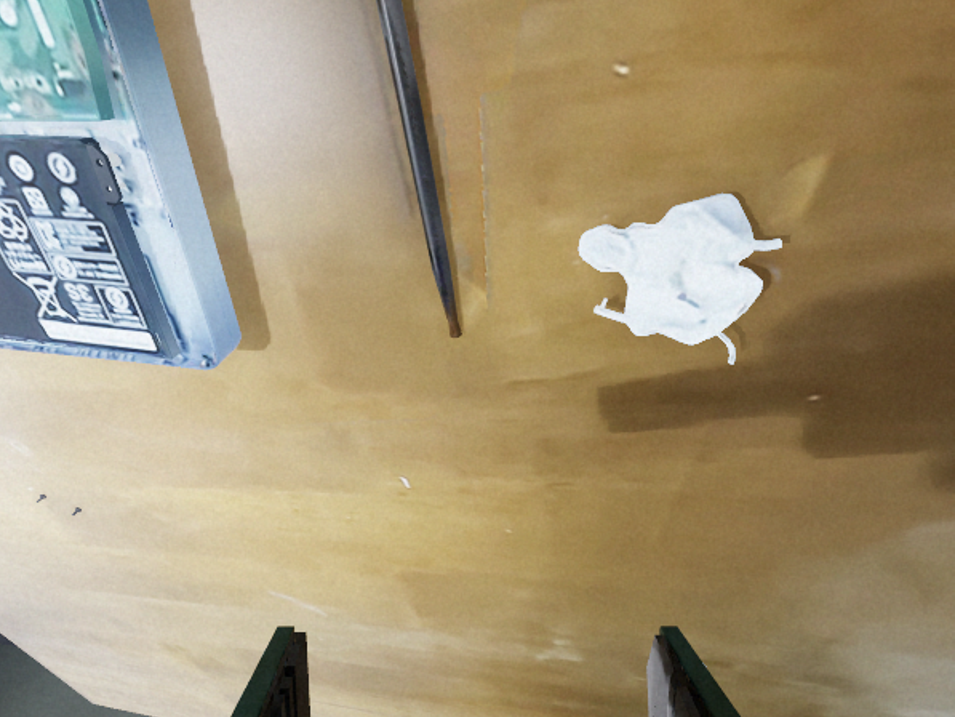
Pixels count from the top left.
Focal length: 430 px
> Which side of the fingers is the black battery @ [7, 239] on, and how far over? A rough figure will do.
About 18 centimeters left, I think.
> Which side of the fingers is the spot at [629, 325] on, and how far over? A rough figure will do.
About 6 centimeters right, I think.
> Which side of the fingers is the white crumpled cloth @ [699, 293] on, and how far over? A rough figure will do.
About 8 centimeters right, I think.
> Which side of the fingers is the long thin dark rod @ [403, 79] on, and how far over? A rough figure will do.
About 2 centimeters left, I think.
> Which side of the fingers is the spot at [112, 272] on, and how far over? A rough figure will do.
About 14 centimeters left, I think.
